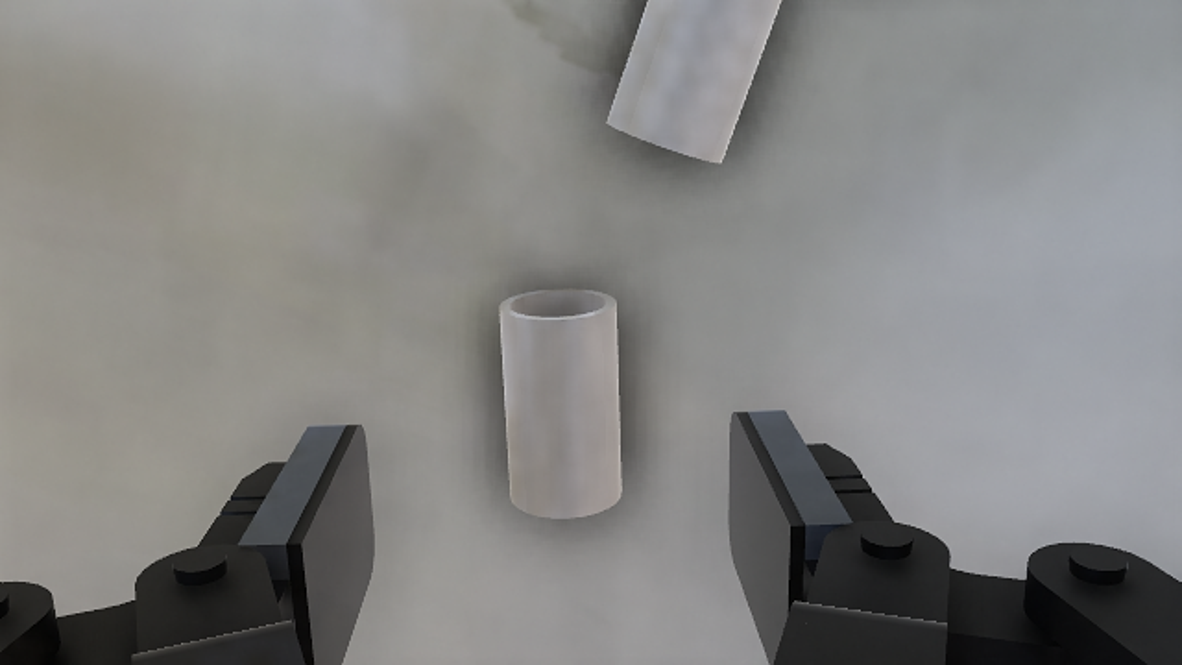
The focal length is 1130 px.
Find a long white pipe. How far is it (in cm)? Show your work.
Location: (693, 58)
Edge pixels: (633, 43), (751, 84)
Size in the image = sqrt((751 - 633)^2 + (84 - 43)^2) = 125 px
Physical size ≈ 1.9 cm
Depth = focal length * physical size / size in the image = 1130 * 1.9 / 125 = 17.2 cm
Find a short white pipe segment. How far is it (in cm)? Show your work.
Location: (545, 438)
Edge pixels: (556, 290), (570, 518)
Size in the image = sqrt((570 - 556)^2 + (518 - 290)^2) = 228 px
Physical size ≈ 3.9 cm
Depth = focal length * physical size / size in the image = 1130 * 3.9 / 228 = 19.3 cm
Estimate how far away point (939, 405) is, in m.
0.205
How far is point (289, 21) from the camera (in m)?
0.180
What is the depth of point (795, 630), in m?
0.088
